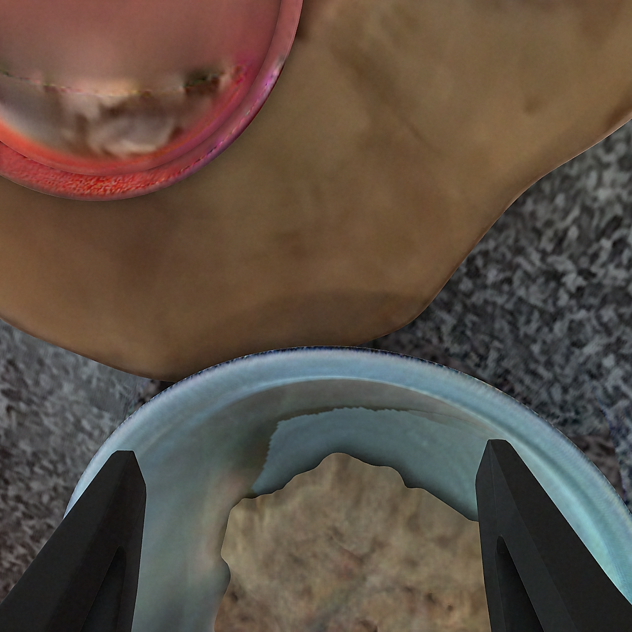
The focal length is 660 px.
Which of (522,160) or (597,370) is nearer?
(522,160)

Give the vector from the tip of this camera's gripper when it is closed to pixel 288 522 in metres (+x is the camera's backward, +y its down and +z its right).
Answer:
(-0.262, 0.093, -0.015)

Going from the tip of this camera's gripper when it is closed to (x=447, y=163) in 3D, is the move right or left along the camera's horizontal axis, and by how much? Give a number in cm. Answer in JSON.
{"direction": "right", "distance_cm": 5.7}

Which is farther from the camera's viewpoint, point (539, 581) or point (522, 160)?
point (522, 160)

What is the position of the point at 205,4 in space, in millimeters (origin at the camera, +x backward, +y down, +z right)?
(-256, -121, -43)

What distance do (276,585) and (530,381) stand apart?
0.605 feet

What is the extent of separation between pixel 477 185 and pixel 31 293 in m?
0.22

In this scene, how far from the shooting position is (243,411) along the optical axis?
35.5 centimetres

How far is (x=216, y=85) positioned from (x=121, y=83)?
3.9cm

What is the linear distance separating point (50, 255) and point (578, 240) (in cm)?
26.8

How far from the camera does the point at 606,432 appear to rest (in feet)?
1.21

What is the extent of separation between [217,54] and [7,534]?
35.8cm

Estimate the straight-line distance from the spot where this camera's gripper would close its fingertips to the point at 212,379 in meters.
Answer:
0.18

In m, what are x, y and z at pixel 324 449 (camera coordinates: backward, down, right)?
(-0.394, 0.080, 0.005)

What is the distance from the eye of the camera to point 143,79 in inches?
10.46

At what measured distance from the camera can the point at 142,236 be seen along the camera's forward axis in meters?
0.31

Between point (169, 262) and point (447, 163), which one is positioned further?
point (169, 262)

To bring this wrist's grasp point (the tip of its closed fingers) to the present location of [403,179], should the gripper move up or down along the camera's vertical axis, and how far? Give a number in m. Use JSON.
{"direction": "up", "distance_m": 0.085}

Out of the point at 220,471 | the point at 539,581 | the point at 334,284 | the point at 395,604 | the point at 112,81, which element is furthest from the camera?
the point at 220,471

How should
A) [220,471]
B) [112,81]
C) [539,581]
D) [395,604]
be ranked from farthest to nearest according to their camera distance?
[220,471] → [395,604] → [112,81] → [539,581]

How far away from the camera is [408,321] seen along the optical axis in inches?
11.70

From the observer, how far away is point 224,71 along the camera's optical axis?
26.2 centimetres

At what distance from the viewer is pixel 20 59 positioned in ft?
0.89

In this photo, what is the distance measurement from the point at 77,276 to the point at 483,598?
0.27 m

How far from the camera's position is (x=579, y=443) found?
371 mm

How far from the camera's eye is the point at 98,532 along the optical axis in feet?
0.31

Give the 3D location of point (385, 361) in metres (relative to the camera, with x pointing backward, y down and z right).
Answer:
(-0.273, 0.019, 0.029)
